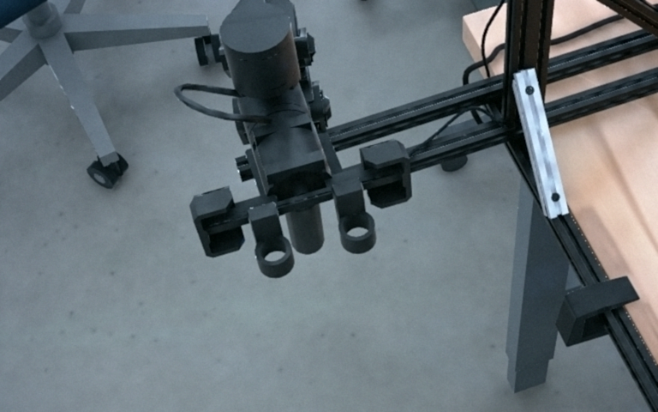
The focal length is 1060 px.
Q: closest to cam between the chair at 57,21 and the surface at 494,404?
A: The surface at 494,404.
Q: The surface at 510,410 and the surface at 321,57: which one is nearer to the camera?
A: The surface at 510,410.
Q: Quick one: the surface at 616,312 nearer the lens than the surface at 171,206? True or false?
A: True.
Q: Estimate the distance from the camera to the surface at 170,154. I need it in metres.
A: Approx. 2.23 metres.
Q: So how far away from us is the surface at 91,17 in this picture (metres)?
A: Approx. 2.26 metres.
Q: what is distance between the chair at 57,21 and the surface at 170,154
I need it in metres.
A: Approx. 0.36 metres.
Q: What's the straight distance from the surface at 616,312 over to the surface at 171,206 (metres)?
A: Approx. 1.30 metres.
